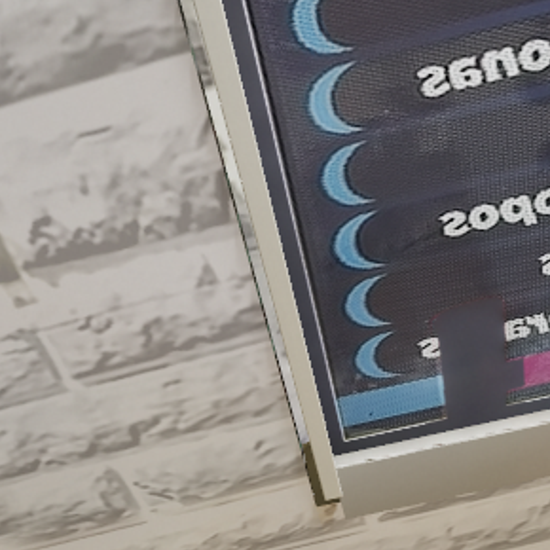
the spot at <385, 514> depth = 0.743 m.
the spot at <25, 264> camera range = 0.564 m.
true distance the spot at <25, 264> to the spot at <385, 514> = 0.314 m.
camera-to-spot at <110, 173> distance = 0.537 m.
